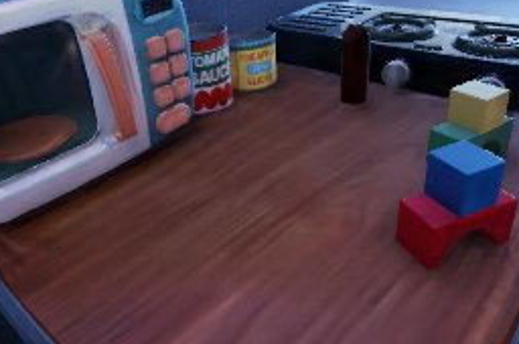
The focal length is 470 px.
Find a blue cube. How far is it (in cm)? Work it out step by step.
Pixel: (453, 166)
Edge pixels: (454, 214), (470, 143)
Span in pixels = sqrt((470 - 454)^2 + (214 - 143)^2) = 73 px
Actual span ≈ 4.3 cm
Distance from the camera = focal length * actual span / span in pixels = 470 * 4.3 / 73 = 27.7 cm
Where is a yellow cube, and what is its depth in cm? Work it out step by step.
Pixel: (477, 114)
Edge pixels: (469, 131), (483, 83)
Span in pixels = sqrt((483 - 469)^2 + (131 - 83)^2) = 50 px
Actual span ≈ 3.8 cm
Distance from the camera = focal length * actual span / span in pixels = 470 * 3.8 / 50 = 35.7 cm
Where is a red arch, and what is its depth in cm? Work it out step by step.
Pixel: (422, 227)
Edge pixels: (395, 232), (510, 229)
Span in pixels = sqrt((510 - 395)^2 + (232 - 229)^2) = 115 px
Actual span ≈ 6.7 cm
Distance from the camera = focal length * actual span / span in pixels = 470 * 6.7 / 115 = 27.4 cm
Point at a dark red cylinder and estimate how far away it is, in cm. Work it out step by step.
Pixel: (355, 49)
Edge pixels: (352, 104), (357, 26)
Span in pixels = sqrt((357 - 352)^2 + (104 - 26)^2) = 78 px
Actual span ≈ 7.9 cm
Distance from the camera = focal length * actual span / span in pixels = 470 * 7.9 / 78 = 47.6 cm
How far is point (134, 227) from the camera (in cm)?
33.2
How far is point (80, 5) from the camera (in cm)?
33.6
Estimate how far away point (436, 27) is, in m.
0.566
